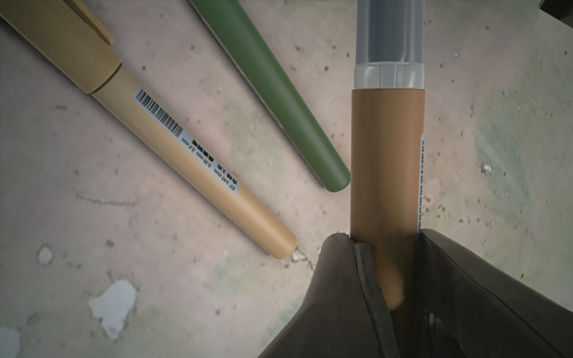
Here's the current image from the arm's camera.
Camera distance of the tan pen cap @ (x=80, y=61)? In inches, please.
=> 5.9 in
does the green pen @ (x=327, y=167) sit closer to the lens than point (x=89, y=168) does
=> no
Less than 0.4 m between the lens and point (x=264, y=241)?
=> yes
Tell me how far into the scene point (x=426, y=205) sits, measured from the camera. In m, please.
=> 0.237 m
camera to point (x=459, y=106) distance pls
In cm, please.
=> 24.2 cm
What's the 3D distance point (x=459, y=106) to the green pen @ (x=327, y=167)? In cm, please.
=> 7.6 cm
